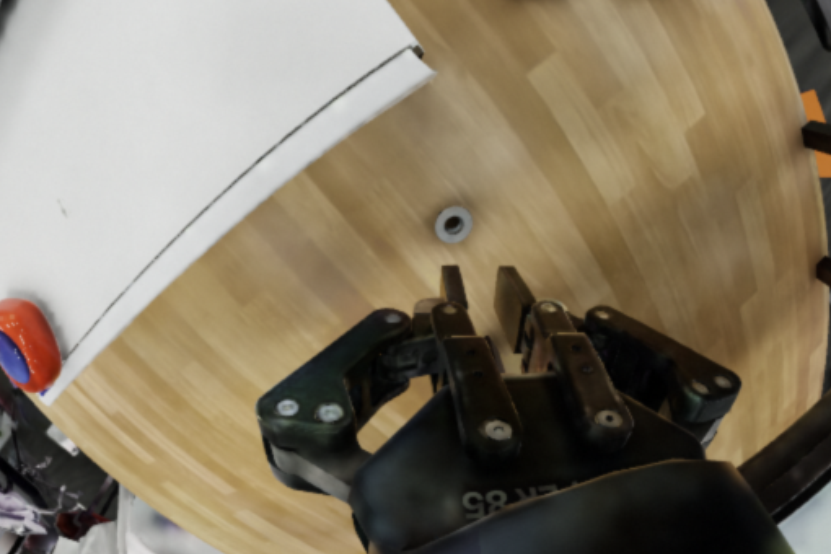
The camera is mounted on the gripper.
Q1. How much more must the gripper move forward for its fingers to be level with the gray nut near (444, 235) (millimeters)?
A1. About 72 mm.

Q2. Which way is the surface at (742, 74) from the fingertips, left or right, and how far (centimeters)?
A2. 22 cm right.

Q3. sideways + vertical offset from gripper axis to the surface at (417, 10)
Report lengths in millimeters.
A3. 24 mm left and 133 mm up.

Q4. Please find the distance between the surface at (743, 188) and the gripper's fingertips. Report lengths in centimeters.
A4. About 26 cm.

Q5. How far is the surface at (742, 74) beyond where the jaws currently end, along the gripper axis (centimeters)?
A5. About 8 cm.

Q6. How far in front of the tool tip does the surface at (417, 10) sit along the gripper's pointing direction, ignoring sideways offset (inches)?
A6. About 3 in.

